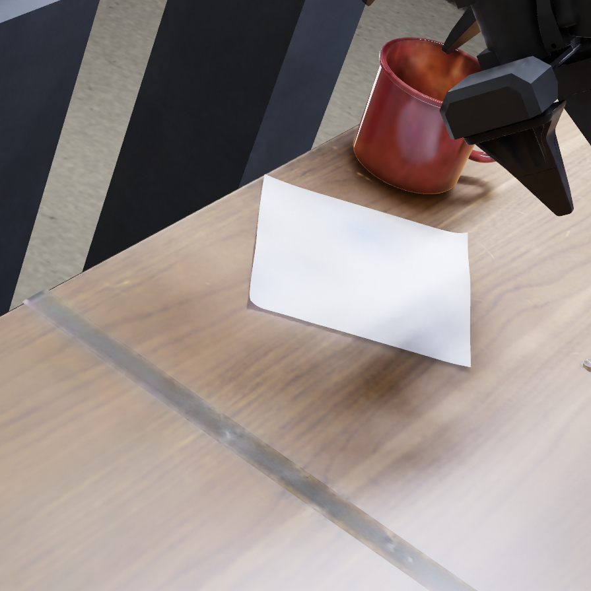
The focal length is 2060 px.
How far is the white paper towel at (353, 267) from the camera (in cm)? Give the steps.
Physical span ≈ 14.7 cm
Endpoints: (256, 239), (470, 301)
Span in pixels = √((470 - 256)² + (301 - 239)²) = 223 px
Depth = focal length · physical span / span in pixels = 2060 · 14.7 / 223 = 135.8 cm
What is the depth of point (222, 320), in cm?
127.0
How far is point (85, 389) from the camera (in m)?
1.176
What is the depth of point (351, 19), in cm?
204.7
